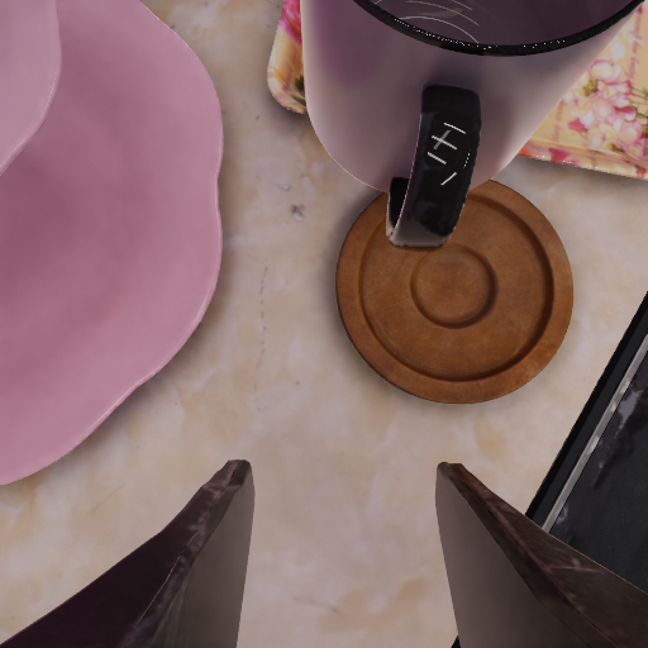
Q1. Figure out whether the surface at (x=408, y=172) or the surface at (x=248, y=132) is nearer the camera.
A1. surface at (x=408, y=172)

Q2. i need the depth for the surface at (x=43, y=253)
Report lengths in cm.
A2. 25.6

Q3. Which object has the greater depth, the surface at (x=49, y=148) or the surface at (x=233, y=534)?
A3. surface at (x=49, y=148)

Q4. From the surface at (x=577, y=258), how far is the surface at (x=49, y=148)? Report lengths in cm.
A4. 26.8

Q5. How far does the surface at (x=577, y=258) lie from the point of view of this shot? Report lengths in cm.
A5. 26.1

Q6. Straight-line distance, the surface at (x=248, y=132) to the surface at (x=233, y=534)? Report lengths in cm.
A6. 22.1

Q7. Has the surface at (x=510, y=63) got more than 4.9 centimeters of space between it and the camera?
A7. Yep

